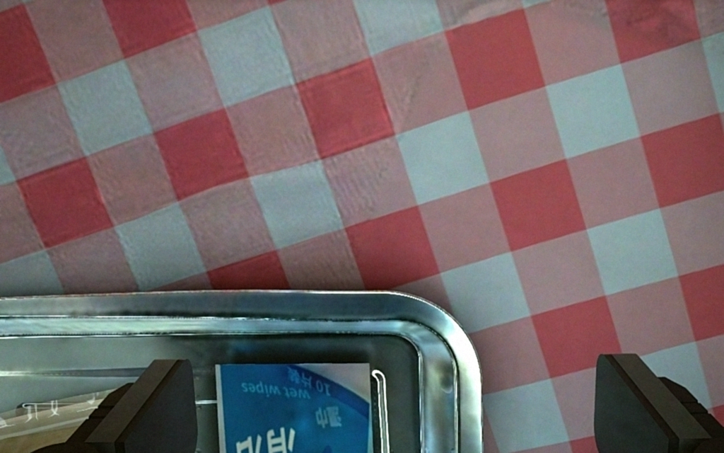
The estimated depth of the point at x=469, y=340 from the camera is 10.5 in.
The point at x=193, y=269 sits 11.1 in from the camera.
The point at x=215, y=262 has a depth from the camera of 11.1 in.
In the real scene, the point at x=346, y=363 and the point at x=469, y=340 are separated by 2.0 in, point to point.
